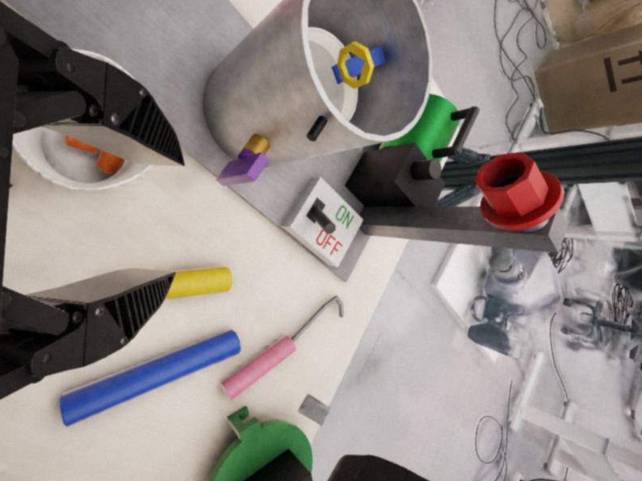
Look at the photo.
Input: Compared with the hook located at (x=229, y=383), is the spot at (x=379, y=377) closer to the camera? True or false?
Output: false
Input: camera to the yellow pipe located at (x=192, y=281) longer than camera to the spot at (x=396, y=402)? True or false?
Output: false
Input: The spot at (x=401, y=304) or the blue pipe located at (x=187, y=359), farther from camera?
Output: the spot at (x=401, y=304)
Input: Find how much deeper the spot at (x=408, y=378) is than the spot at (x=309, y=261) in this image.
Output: 115.5 cm
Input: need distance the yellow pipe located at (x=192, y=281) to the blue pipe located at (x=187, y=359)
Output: 6.7 cm
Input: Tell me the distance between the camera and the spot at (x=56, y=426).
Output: 24.3 cm
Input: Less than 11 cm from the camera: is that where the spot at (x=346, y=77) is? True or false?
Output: false
